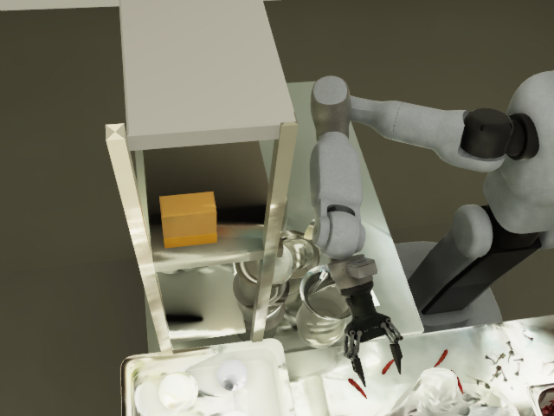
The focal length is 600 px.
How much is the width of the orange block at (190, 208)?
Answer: I'd estimate 89 millimetres.
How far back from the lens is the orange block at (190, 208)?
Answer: 987 millimetres from the camera.
